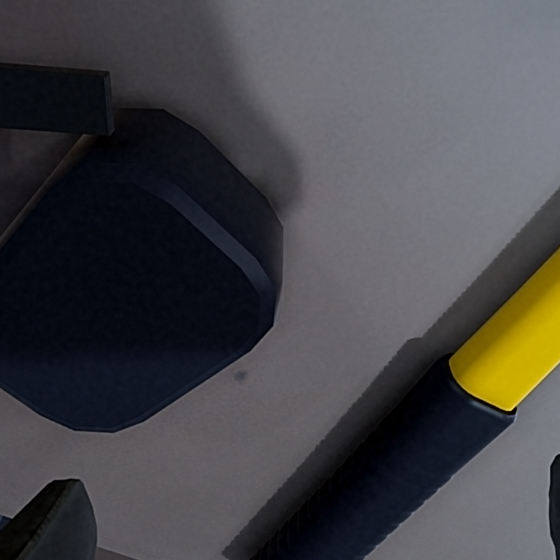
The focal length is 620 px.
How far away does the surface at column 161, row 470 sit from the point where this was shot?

About 22.9 cm from the camera.

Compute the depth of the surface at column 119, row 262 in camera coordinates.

About 13.6 cm.

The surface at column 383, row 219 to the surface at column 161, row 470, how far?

About 12.7 cm apart.

